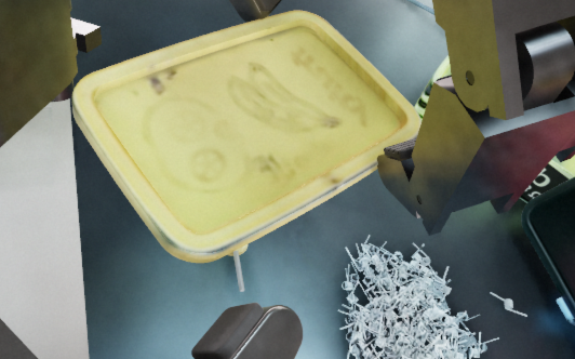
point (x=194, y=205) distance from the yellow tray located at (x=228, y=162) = 0.020 m
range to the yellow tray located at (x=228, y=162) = 0.153 m
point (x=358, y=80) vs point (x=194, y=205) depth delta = 0.052 m
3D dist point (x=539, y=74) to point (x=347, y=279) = 0.168 m
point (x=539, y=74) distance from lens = 0.090 m
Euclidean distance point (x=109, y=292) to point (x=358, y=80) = 0.144 m
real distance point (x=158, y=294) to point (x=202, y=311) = 0.022 m
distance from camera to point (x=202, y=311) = 0.220 m
